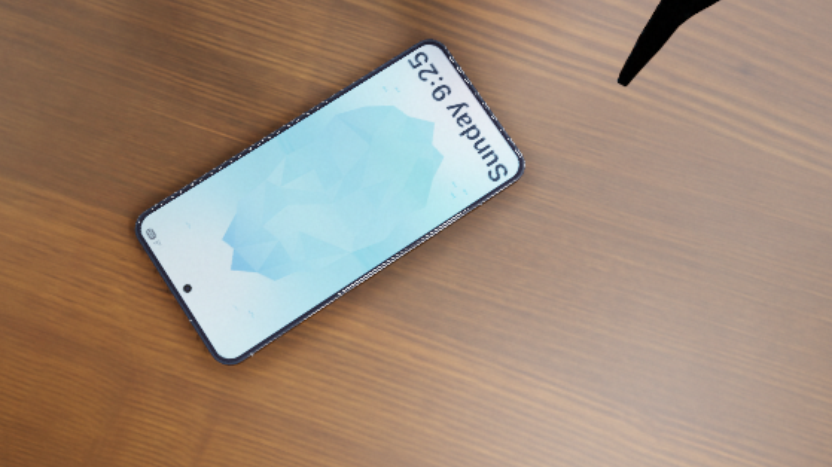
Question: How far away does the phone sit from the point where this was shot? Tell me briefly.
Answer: The depth is 14.7in.

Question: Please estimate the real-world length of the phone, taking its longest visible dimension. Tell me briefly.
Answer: My estimate is 5.8in.

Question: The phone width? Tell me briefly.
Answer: About 2.8in.

